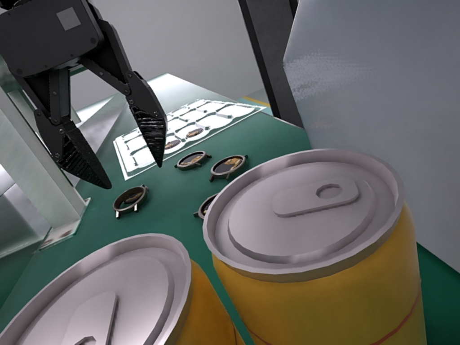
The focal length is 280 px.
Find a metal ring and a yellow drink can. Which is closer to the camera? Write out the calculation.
Metal ring: at (118, 202), depth ≈ 35.4 cm
Yellow drink can: at (340, 231), depth ≈ 6.5 cm
Comparison: 6.5 < 35.4
Closer: yellow drink can
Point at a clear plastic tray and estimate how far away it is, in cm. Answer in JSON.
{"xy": [223, 113], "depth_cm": 55.3}
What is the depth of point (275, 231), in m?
0.073
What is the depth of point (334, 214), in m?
0.071
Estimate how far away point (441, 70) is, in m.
0.091
